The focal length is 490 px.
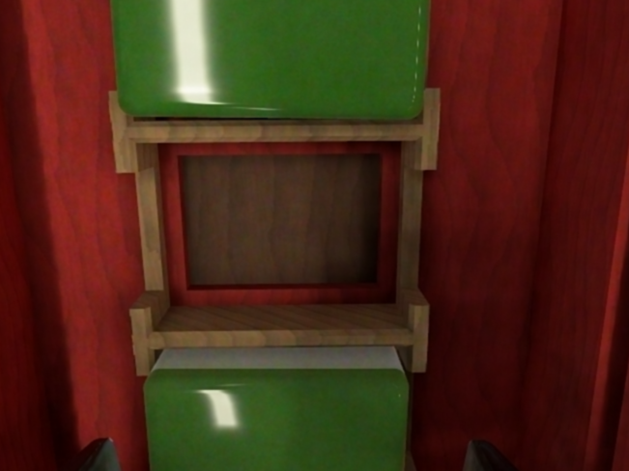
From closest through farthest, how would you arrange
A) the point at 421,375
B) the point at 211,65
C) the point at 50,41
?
1. the point at 211,65
2. the point at 50,41
3. the point at 421,375

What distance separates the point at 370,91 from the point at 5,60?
0.261 feet

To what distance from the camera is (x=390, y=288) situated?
0.117 meters

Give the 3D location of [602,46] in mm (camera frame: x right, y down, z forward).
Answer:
(53, -34, 89)

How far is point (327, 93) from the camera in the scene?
0.264ft

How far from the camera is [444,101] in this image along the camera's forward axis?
107 millimetres

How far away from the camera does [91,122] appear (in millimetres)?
106

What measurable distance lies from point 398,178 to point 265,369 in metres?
0.051

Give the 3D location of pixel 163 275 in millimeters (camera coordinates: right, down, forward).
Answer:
(-34, 9, 111)

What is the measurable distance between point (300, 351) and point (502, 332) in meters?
0.052

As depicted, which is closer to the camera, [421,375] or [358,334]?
[358,334]

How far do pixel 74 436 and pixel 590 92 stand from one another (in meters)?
0.142

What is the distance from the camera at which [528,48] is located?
0.104 meters

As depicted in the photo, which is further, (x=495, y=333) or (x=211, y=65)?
(x=495, y=333)

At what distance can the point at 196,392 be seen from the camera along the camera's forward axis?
0.093 metres

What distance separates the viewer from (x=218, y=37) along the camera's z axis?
0.256 ft

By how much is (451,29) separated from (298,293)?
68mm

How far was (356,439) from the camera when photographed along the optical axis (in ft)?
0.317

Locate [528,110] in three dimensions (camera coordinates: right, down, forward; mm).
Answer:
(47, -28, 107)

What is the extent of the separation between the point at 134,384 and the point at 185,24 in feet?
0.286

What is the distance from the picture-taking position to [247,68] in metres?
0.079

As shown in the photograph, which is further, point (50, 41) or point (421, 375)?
point (421, 375)

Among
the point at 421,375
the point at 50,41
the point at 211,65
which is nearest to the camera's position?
the point at 211,65
